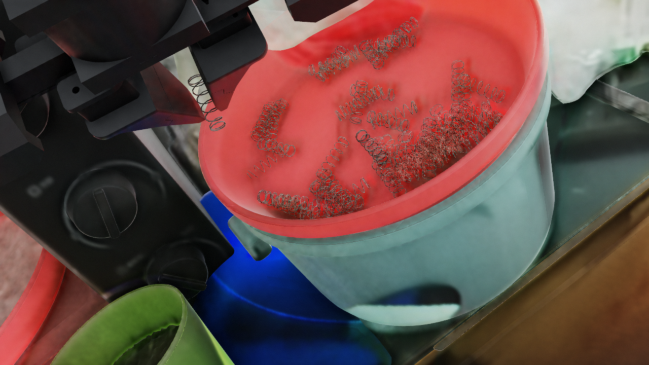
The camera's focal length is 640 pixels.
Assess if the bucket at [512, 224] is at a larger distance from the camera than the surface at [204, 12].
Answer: Yes
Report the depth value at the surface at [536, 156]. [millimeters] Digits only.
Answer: 370
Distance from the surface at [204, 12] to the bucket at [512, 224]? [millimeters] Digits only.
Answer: 220
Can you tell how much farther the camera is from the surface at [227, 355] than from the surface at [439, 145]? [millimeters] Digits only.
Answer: 88
